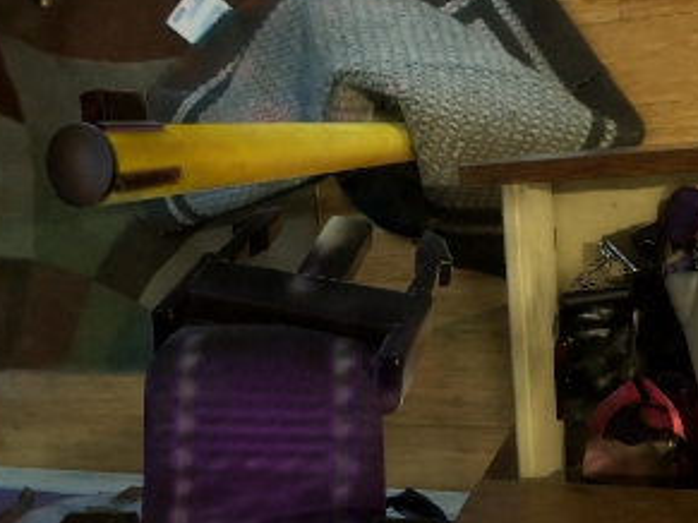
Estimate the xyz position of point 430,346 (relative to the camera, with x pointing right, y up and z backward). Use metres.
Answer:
(0.148, -0.156, -1.713)

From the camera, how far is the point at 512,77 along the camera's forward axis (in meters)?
1.45

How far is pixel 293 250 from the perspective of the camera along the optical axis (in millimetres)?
1769

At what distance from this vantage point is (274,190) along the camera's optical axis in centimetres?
169.8

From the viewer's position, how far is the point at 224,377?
0.10 metres

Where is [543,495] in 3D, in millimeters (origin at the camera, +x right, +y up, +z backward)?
(134, -161, -647)

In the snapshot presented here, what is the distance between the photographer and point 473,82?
1.42 metres

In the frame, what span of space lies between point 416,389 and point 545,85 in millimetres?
605

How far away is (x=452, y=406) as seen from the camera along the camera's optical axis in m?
1.72

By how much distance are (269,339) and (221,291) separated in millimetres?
10

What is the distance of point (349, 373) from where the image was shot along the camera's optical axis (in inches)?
4.11

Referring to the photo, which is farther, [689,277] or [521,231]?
[689,277]

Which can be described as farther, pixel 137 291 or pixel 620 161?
pixel 137 291

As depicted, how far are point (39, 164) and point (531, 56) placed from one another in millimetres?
1029

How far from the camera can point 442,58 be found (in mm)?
1418

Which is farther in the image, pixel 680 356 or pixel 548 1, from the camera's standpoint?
pixel 548 1

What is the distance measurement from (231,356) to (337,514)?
0.069 feet
